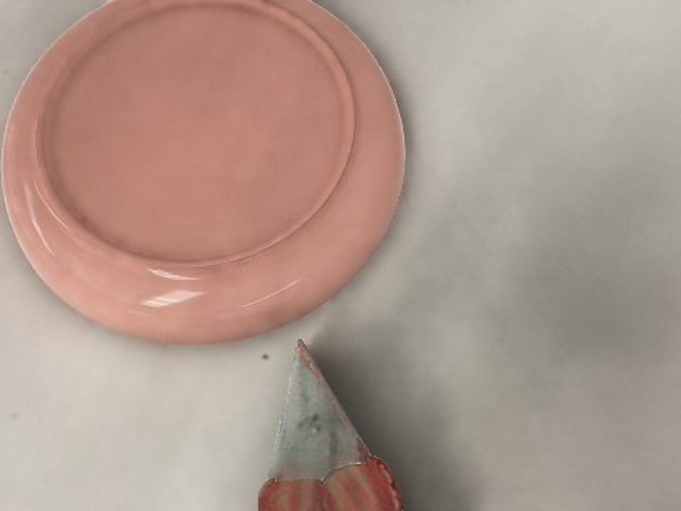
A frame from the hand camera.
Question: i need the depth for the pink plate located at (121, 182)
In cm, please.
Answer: I'd estimate 27.1 cm.

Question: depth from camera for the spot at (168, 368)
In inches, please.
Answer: Maybe 10.6 in.

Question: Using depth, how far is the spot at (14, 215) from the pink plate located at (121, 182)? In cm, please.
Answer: Straight line: 5.0 cm.

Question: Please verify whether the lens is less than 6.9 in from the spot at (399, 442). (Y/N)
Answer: N

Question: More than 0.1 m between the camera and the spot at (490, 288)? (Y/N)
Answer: Y

